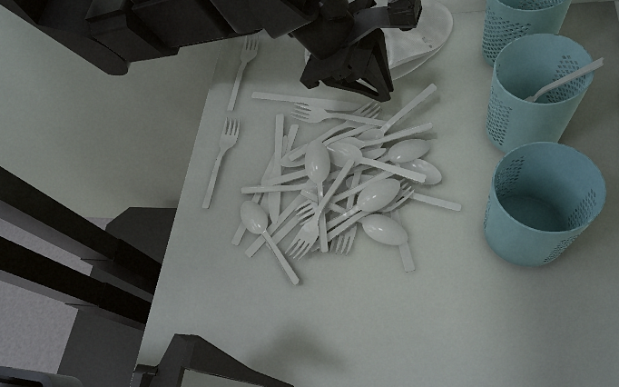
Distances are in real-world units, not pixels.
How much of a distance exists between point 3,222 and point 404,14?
6.460ft

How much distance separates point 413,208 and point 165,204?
1176mm

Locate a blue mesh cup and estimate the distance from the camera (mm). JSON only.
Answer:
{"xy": [533, 194], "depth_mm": 500}

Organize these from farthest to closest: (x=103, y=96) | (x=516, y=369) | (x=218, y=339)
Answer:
1. (x=103, y=96)
2. (x=218, y=339)
3. (x=516, y=369)

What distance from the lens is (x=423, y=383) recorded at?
1.467 ft

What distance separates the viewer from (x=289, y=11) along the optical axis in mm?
420

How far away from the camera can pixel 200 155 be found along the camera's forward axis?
0.639 metres

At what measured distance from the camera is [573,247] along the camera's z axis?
0.475 m

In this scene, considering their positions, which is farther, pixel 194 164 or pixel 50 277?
pixel 50 277

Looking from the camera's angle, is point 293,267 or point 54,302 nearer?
point 293,267

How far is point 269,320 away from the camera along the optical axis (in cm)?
51.0

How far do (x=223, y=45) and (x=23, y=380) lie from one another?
57.0 centimetres

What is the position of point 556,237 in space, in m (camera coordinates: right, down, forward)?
(0.213, 0.038, 0.389)

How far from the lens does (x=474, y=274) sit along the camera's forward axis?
1.588ft

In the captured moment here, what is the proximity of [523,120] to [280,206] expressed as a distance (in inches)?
11.52

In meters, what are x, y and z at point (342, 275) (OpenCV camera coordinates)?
(0.038, 0.094, 0.515)

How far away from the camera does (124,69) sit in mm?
629

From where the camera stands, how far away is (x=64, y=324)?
156.4 centimetres

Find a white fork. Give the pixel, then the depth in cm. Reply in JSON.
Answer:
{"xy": [319, 115], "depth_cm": 62.1}
